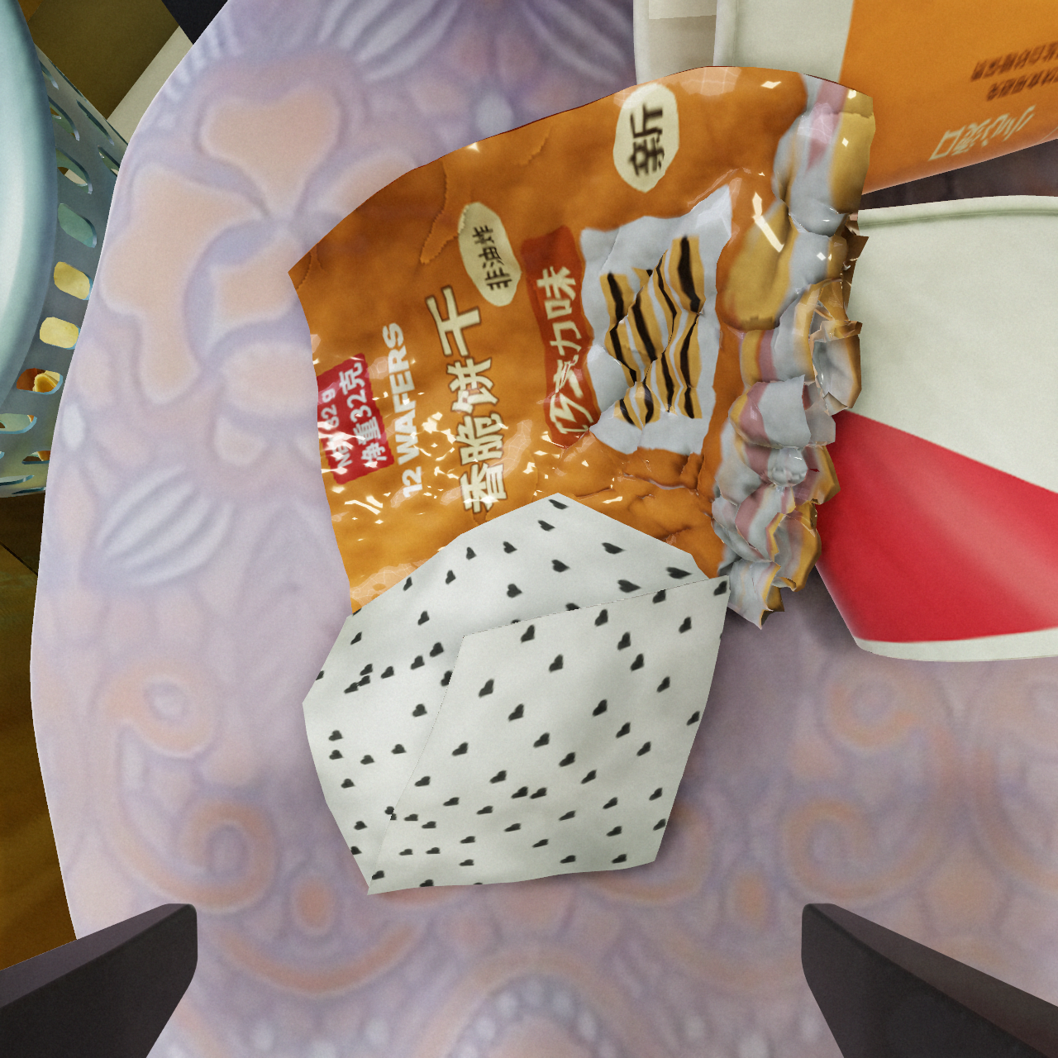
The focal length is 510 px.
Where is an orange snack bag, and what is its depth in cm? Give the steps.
Pixel: (686, 412)
Edges: (310, 330), (860, 352)
Span in pixels = sqrt((860 - 310)^2 + (352 - 330)^2) = 550 px
Physical span: about 10.7 cm
Distance = focal length * physical span / span in pixels = 510 * 10.7 / 550 = 9.9 cm
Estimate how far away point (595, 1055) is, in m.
0.12
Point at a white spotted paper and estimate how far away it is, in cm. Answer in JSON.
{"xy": [521, 719], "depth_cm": 9.6}
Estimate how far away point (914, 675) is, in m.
0.12
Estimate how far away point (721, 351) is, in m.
0.08
